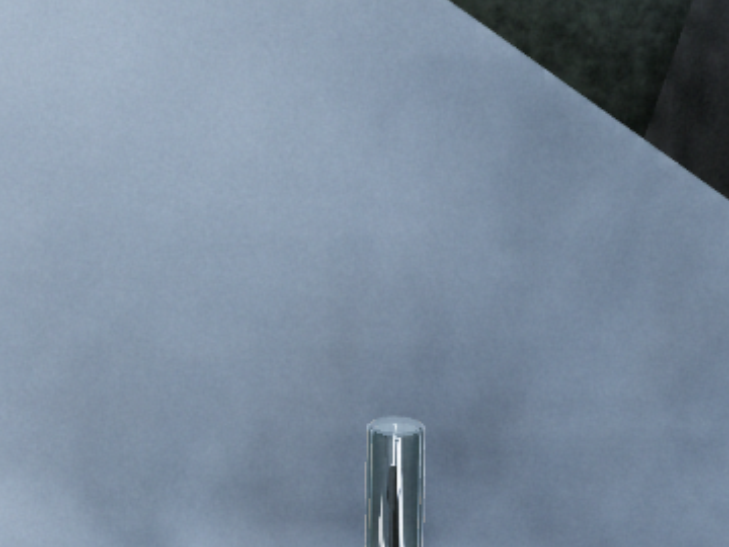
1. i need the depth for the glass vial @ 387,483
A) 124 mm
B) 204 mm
A
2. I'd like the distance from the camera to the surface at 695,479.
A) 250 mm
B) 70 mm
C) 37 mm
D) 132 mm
D
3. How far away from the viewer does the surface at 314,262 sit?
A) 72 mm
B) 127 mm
B
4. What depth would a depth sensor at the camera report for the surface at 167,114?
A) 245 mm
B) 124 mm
B
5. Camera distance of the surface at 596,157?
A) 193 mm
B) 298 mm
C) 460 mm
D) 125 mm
D
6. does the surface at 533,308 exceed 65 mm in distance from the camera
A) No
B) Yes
B
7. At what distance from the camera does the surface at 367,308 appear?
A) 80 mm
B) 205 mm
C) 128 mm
C
